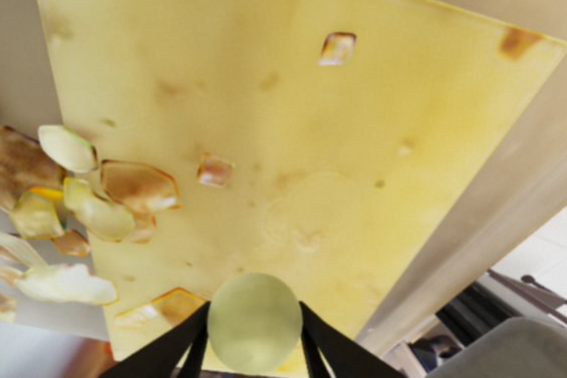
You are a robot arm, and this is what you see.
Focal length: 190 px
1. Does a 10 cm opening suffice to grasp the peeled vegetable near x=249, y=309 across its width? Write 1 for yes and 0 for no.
1
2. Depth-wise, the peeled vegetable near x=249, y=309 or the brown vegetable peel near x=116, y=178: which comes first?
The peeled vegetable
